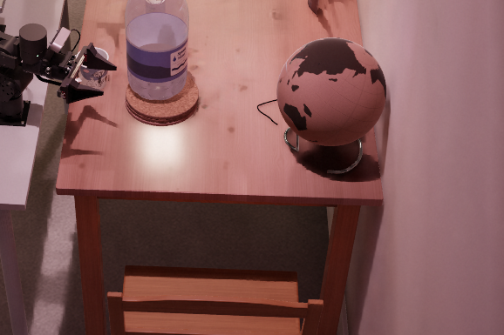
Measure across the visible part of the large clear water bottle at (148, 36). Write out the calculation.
True size ≈ 14.6 cm
Endpoints: (125, 36), (188, 36)
Size in the image = 188 − 125 = 63 px
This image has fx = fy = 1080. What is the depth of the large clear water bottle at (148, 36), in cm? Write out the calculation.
Distance = focal length × true size / size in the image = 1080 × 14.6 / 63 = 250.3 cm
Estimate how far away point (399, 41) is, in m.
2.328
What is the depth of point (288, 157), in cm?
253.7
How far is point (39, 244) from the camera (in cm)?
331.4
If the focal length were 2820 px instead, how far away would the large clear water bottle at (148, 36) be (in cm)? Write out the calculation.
Distance = focal length × true size / size in the image = 2820 × 14.6 / 63 = 653.5 cm
